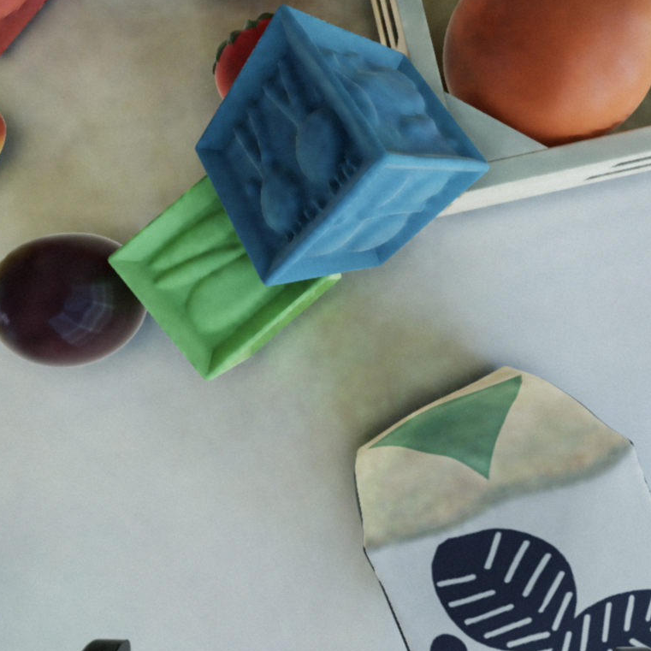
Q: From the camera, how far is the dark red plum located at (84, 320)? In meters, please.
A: 0.169 meters
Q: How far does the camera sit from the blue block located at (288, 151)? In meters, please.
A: 0.120 meters
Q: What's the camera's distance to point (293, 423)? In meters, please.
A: 0.213 meters
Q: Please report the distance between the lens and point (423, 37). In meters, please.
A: 0.141 meters
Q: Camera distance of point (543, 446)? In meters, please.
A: 0.137 meters
